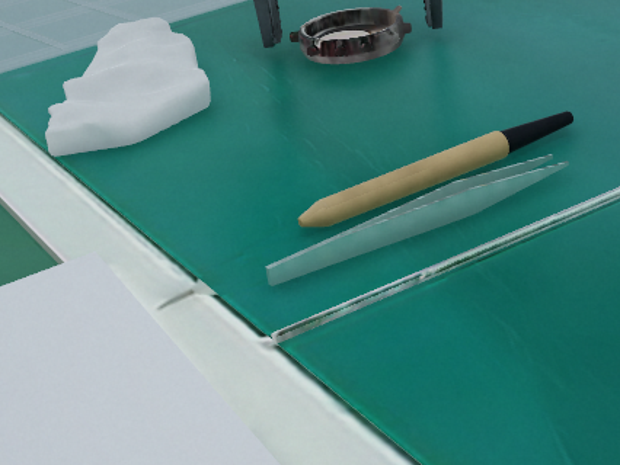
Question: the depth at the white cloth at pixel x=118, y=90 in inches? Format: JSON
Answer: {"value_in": 20.8}

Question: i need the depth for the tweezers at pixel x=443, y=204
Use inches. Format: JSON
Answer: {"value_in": 15.2}

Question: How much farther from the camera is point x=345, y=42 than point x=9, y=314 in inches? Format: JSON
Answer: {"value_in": 6.7}

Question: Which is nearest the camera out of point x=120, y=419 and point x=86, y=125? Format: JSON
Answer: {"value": "point x=120, y=419"}

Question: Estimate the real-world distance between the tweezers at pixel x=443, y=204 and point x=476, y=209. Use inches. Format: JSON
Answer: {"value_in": 0.5}

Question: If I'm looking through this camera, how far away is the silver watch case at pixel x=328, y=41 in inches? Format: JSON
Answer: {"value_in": 21.2}

